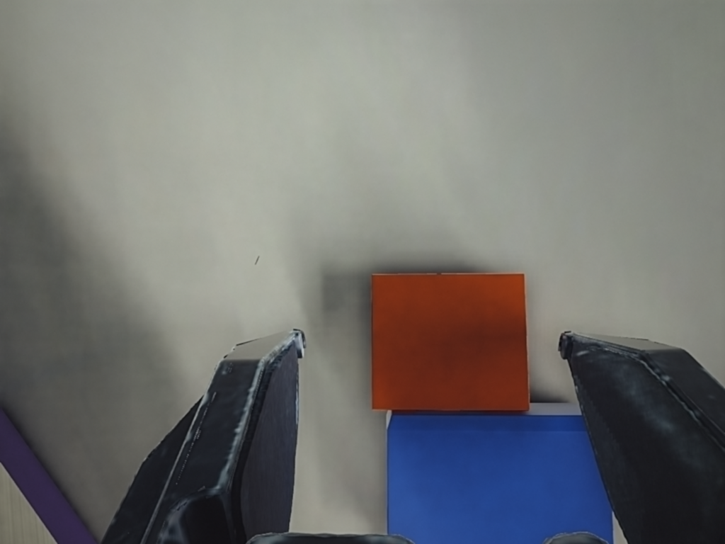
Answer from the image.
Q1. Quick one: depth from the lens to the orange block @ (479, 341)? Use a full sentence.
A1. The orange block @ (479, 341) lies at roughly 11.6 cm from the camera.

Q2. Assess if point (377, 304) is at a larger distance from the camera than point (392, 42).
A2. nope

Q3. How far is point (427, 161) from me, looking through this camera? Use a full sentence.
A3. The distance between the lens and point (427, 161) is 13.6 cm.

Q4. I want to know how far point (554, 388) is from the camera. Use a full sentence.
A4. From where the picture was taken, point (554, 388) is about 13.0 cm away.

